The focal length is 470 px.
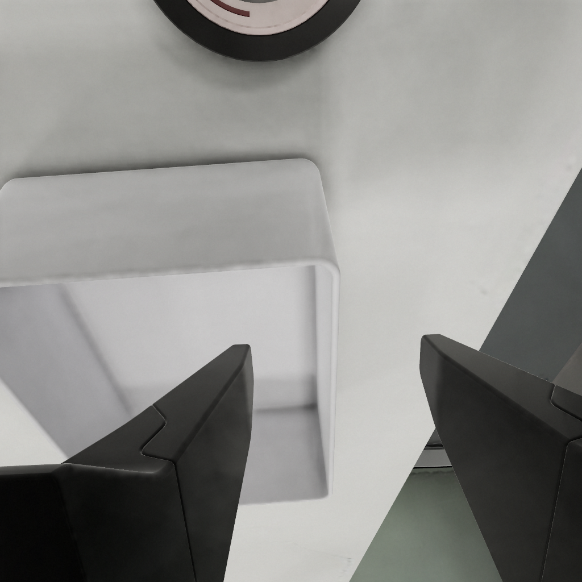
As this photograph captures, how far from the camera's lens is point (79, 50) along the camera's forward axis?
5.14 inches

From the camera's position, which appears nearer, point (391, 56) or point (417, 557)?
point (391, 56)

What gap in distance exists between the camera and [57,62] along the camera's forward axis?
0.434ft

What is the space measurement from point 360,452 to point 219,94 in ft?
0.81

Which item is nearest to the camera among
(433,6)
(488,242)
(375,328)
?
(433,6)

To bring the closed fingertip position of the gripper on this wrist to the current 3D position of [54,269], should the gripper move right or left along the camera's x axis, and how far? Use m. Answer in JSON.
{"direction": "left", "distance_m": 0.070}

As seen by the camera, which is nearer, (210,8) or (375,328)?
(210,8)

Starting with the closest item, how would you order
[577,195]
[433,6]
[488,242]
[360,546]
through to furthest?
1. [433,6]
2. [488,242]
3. [360,546]
4. [577,195]

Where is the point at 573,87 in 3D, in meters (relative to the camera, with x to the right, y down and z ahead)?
(0.086, -0.062, 0.145)

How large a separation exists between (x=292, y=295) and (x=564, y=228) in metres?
1.17

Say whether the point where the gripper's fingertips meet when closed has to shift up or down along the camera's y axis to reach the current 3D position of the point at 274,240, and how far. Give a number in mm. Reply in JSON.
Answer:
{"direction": "up", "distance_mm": 30}

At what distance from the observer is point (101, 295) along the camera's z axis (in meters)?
0.19

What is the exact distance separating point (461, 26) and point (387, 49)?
20 millimetres

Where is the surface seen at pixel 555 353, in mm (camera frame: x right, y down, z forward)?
(844, 199, 1515)

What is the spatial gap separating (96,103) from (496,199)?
0.14 m

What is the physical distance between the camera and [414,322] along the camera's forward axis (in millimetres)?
220

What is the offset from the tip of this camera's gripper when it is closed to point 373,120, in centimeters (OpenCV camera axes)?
(1.5, -7.0, 3.8)

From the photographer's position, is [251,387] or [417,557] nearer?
[251,387]

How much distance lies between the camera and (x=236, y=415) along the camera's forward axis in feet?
0.29

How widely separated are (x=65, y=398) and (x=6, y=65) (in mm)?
118

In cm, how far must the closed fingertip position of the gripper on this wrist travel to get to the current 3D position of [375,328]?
11.4

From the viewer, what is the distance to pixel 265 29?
0.11m

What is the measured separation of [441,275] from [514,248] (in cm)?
3.0

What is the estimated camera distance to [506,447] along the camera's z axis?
2.87 inches

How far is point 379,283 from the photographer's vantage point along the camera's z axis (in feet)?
0.66

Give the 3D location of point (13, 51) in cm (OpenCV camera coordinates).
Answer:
(-7.6, -6.6, 13.0)

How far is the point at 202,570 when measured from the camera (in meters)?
0.07
